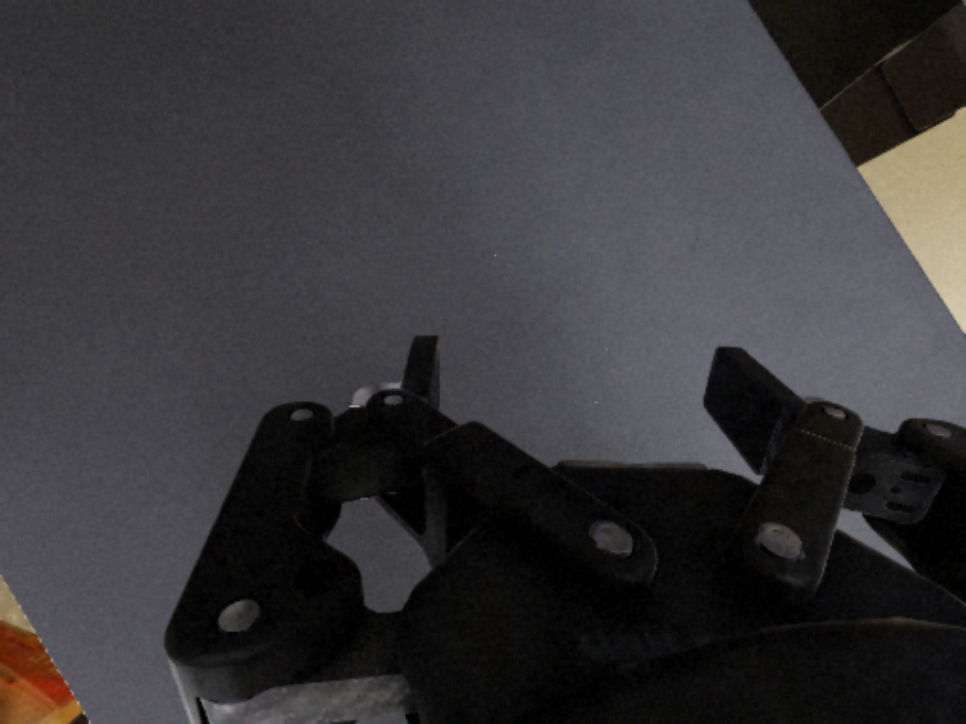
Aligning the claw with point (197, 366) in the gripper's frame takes 23.6 cm to the left and 9.8 cm down.
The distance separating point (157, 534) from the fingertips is 38.2 cm.
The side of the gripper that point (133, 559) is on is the left.
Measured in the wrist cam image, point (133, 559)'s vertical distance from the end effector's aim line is 24.1 cm down.
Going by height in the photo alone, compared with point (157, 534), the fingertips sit higher.
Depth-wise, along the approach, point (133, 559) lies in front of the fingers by 14.1 cm.
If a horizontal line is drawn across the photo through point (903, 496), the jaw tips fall above it.
